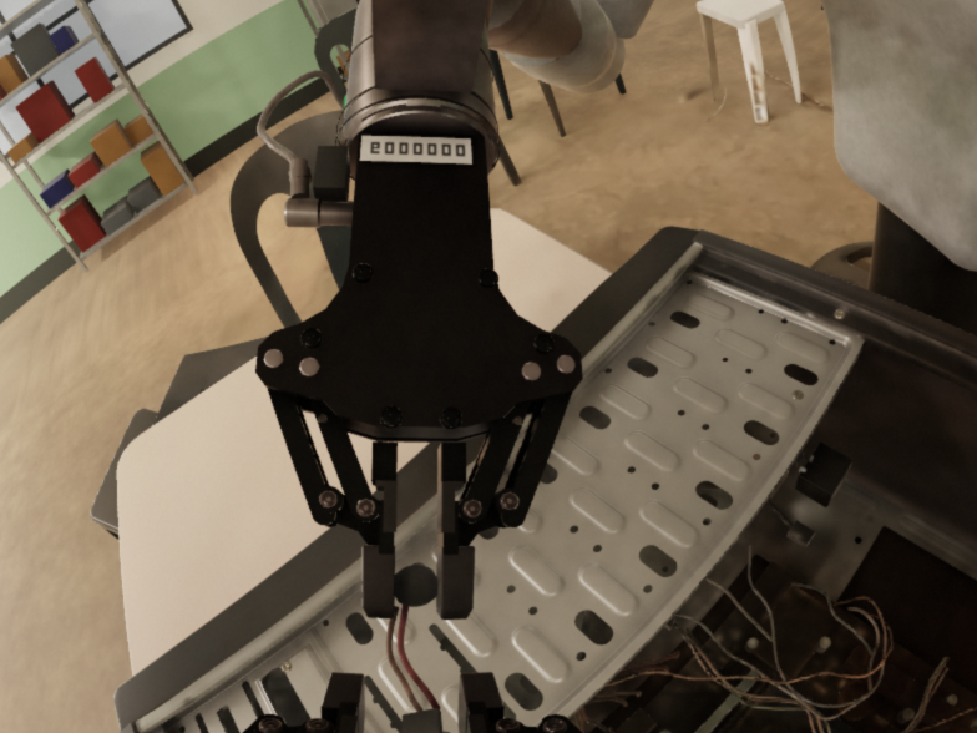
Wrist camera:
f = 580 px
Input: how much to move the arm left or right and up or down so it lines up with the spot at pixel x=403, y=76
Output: 3 millimeters to the left and 177 millimeters up
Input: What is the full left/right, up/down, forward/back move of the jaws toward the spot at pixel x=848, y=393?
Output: 255 millimeters to the right, 61 millimeters up and 137 millimeters forward
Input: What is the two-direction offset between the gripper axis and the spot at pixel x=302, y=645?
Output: 49 millimeters to the left and 45 millimeters down
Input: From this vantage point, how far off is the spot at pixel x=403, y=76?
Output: roughly 177 millimeters
